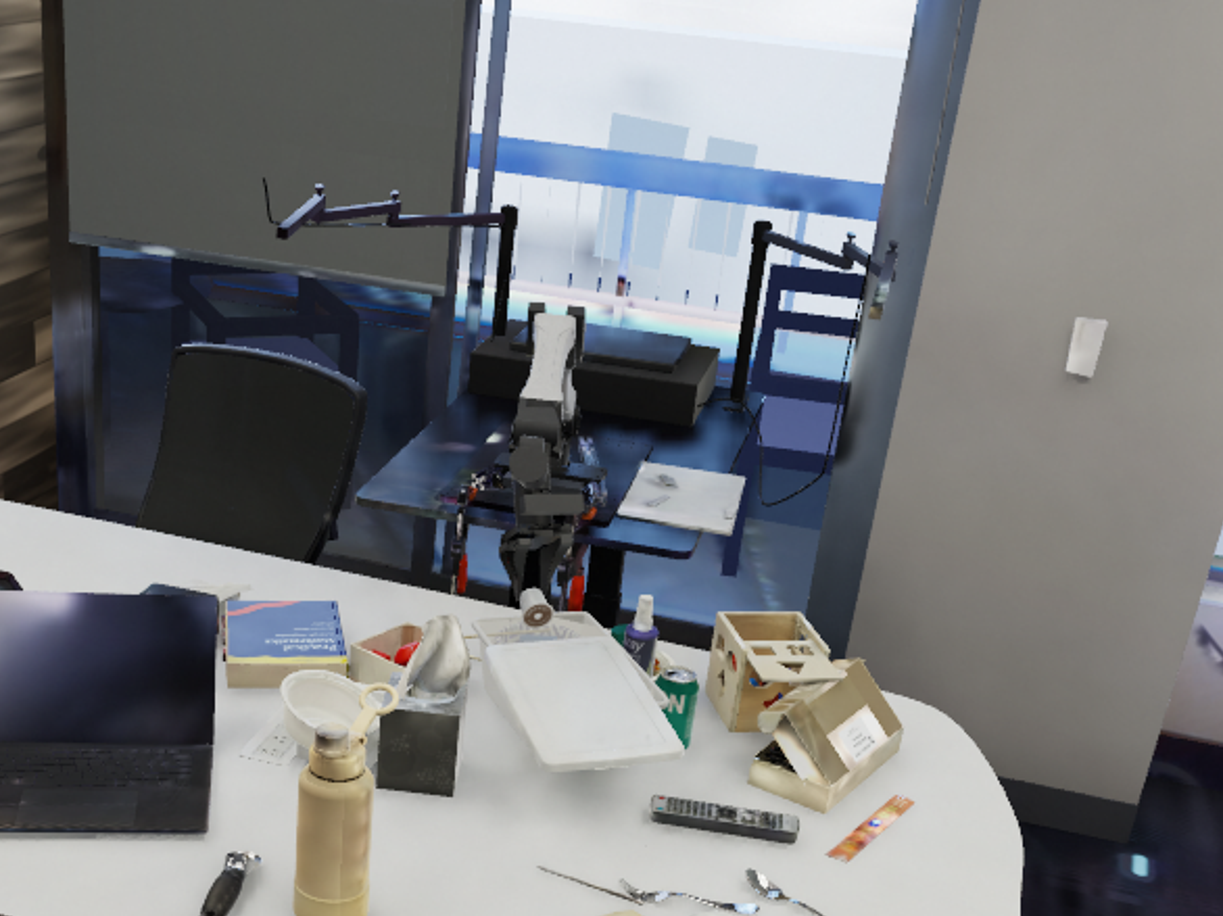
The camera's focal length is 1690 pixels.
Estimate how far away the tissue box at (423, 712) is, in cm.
239.5
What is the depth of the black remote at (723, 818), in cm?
226.8
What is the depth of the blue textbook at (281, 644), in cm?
263.4
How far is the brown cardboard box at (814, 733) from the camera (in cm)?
243.1
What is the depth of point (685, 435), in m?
3.408
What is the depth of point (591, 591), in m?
3.877
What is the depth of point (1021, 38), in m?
3.257
